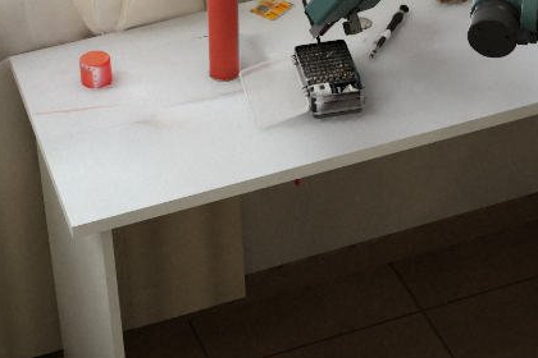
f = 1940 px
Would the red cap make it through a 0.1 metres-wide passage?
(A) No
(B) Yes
B
